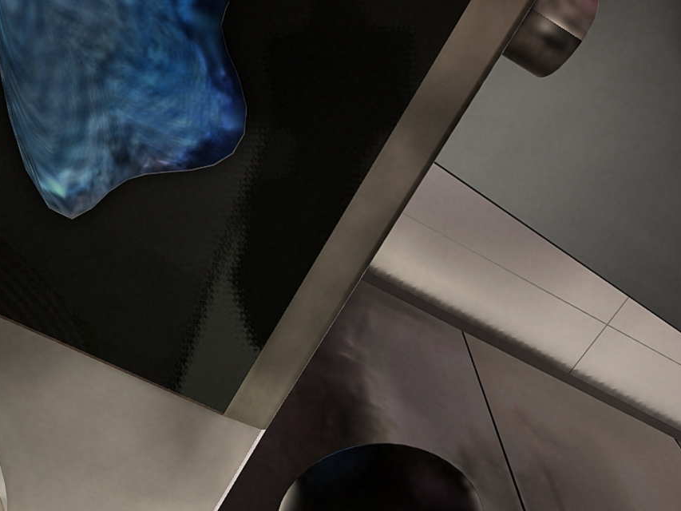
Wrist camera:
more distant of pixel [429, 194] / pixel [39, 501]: pixel [429, 194]
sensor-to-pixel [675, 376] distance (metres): 1.222
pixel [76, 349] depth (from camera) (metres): 0.290
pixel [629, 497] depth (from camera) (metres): 0.874
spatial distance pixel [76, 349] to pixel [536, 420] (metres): 0.753
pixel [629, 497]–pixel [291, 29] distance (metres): 0.818
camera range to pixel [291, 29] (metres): 0.244
